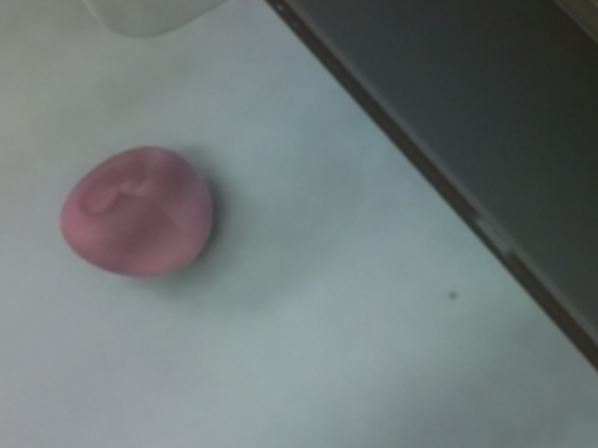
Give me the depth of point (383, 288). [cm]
roughly 35.9 cm
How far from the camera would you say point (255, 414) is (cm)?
roughly 35.1 cm
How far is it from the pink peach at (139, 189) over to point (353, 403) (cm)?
roughly 13.4 cm
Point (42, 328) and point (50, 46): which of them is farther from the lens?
point (50, 46)
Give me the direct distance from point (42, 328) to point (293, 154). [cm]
roughly 14.9 cm
